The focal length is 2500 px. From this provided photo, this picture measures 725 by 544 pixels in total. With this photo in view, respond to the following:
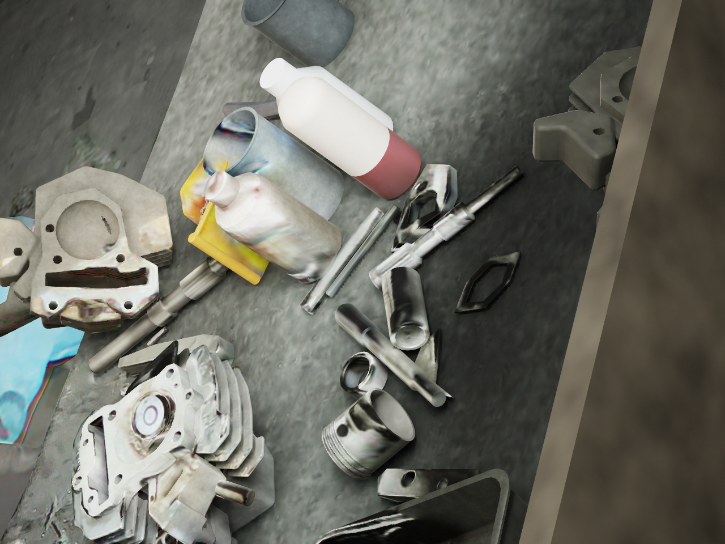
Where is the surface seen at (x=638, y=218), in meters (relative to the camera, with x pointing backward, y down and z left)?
(-1.419, -0.030, -0.156)

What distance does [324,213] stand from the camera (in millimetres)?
2036

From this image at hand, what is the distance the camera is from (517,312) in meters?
1.820

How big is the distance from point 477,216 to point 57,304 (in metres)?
0.410

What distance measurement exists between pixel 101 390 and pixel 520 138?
1.578 ft

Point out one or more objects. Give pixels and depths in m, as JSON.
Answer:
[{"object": "metal ring", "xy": [375, 371], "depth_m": 1.883}, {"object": "white red cylindrical container", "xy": [310, 109], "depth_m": 1.915}, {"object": "piston", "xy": [346, 441], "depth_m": 1.816}, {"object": "finned engine cylinder", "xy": [135, 489], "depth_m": 1.862}, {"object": "stepped metal shaft", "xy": [460, 217], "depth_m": 1.898}, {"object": "bottle", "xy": [284, 217], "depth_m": 1.967}]

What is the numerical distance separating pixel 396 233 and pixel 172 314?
10.82 inches

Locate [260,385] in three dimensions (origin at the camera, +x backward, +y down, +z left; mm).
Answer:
(-1998, 90, 82)

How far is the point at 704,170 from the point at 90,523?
24.39 inches

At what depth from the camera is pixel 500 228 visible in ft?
6.170

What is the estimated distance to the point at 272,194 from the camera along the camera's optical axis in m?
1.963

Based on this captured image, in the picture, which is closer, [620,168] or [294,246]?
[620,168]

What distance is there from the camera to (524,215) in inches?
73.56

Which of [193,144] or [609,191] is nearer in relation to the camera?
[609,191]

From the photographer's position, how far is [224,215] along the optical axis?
196.0 cm

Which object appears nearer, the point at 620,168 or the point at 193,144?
the point at 620,168

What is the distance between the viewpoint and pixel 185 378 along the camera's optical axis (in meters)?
1.883

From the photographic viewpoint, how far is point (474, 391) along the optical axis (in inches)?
71.47
